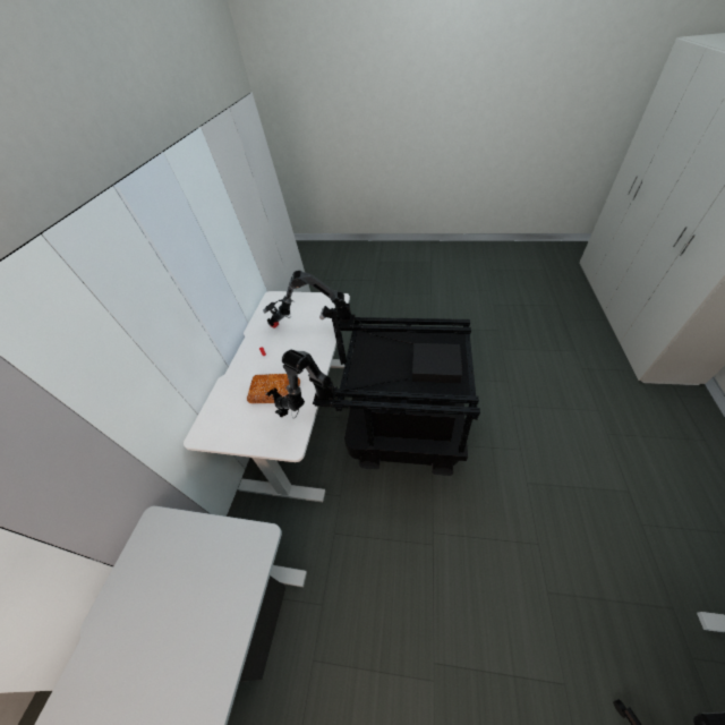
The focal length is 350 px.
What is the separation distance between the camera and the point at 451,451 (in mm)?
2194

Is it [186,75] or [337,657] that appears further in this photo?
[186,75]

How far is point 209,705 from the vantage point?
114.9 cm

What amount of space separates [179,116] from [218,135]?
0.792m

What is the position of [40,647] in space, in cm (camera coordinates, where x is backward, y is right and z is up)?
(-118.9, -110.6, -97.8)

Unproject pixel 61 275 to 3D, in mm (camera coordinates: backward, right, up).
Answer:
(-1217, -1056, 304)

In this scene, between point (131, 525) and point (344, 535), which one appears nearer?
point (131, 525)

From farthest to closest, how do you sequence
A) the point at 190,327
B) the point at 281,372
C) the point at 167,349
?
the point at 281,372 > the point at 190,327 > the point at 167,349

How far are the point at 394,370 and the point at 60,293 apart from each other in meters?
1.477

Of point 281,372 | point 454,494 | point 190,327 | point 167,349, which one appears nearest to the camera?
point 167,349

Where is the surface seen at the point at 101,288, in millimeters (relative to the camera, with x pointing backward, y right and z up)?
(-1362, -1027, 292)

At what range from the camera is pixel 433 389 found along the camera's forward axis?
1.853 metres

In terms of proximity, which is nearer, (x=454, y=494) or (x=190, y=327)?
(x=190, y=327)

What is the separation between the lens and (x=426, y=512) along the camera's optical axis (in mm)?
2178

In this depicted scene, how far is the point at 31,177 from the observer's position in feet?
5.262

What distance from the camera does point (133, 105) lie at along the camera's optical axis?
83.30 inches

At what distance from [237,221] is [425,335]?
4.695 ft

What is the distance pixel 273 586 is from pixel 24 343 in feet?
5.006

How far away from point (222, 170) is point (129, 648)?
2.358 m

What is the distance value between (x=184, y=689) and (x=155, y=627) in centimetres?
24.2

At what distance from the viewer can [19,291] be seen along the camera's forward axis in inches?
43.14

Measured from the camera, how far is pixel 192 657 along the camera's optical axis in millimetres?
1235

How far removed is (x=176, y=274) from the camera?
1.750 metres
